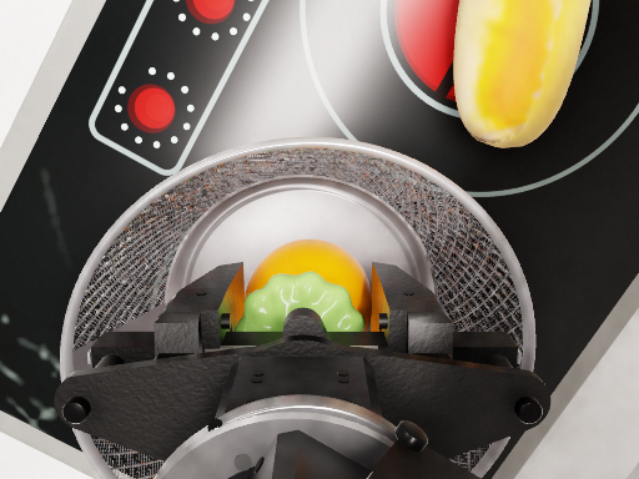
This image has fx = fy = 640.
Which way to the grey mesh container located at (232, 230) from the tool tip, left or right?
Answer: left
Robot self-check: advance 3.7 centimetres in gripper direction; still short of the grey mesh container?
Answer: no
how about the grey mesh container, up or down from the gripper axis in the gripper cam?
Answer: up
